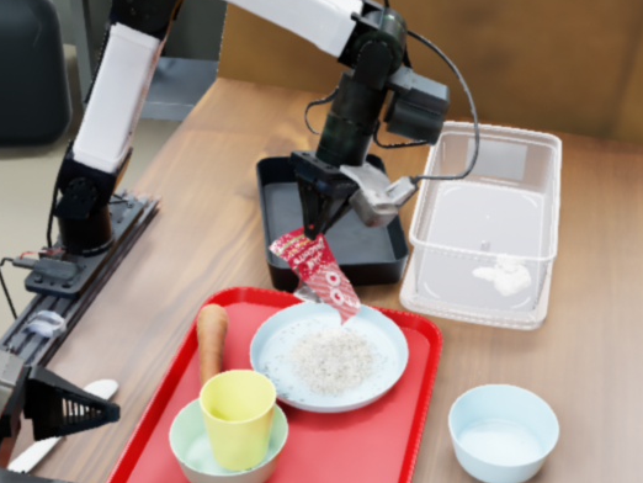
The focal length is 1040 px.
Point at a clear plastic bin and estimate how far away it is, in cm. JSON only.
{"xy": [510, 221], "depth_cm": 151.3}
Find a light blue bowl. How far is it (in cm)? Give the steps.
Position in the image: (484, 414)
Edge pixels: (454, 402), (544, 462)
Span in pixels = √((544 - 454)² + (462 - 402)²) = 108 px
Real span ≈ 12.1 cm
Depth = focal length · real span / span in pixels = 1040 · 12.1 / 108 = 116.5 cm
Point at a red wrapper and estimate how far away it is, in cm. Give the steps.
Position in the image: (301, 249)
Edge pixels: (294, 291), (338, 266)
Span in pixels = √((338 - 294)² + (291 - 266)²) = 51 px
Real span ≈ 6.1 cm
Depth = focal length · real span / span in pixels = 1040 · 6.1 / 51 = 124.4 cm
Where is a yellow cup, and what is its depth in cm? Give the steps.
Position in the image: (248, 424)
Edge pixels: (237, 369), (237, 470)
Span in pixels = 470 - 369 = 101 px
Real span ≈ 10.3 cm
Depth = focal length · real span / span in pixels = 1040 · 10.3 / 101 = 106.1 cm
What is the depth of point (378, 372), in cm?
123.1
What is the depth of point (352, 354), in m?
1.24
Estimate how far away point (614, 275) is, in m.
1.44
